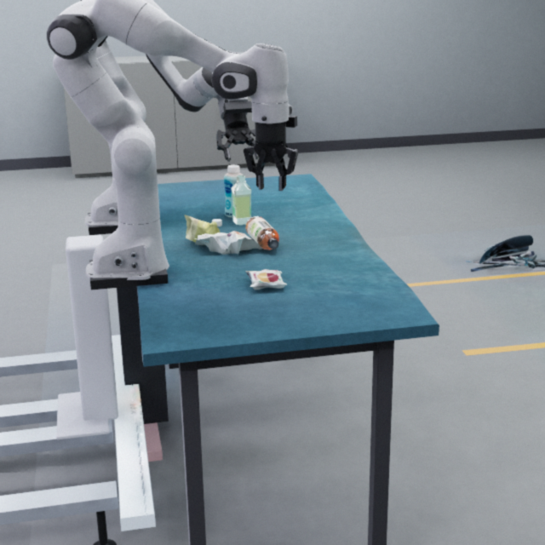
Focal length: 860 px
real distance the white square snack packet at <257, 276> to the tea drink bottle at <261, 225> (m) = 0.34
measured distance the clear bottle at <243, 201> to the surface at <375, 263> (m) = 0.55
the white square snack packet at <257, 276>/the clear bottle at <243, 201> farther from lens = clear bottle
the tea drink bottle at <261, 225> range from camera (m) = 2.57
nearest to cam (the white snack bag at <220, 241>|the surface at <355, 369>) = white snack bag at <220, 241>
